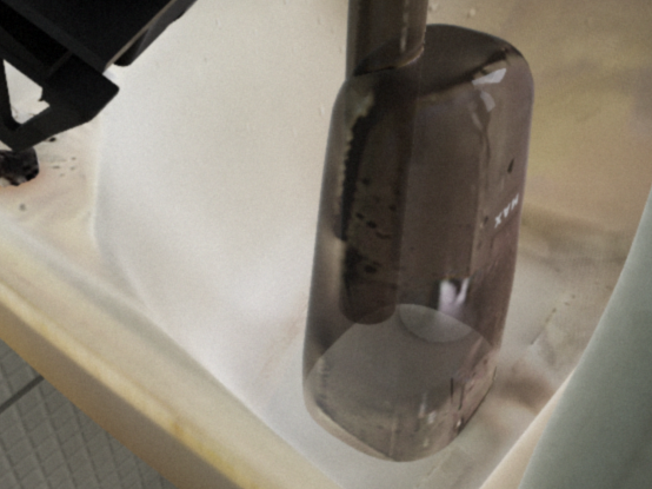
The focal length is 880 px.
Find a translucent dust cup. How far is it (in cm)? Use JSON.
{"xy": [423, 97], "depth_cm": 36.6}
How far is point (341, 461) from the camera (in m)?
0.500
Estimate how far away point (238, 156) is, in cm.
60.9
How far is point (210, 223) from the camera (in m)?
0.579
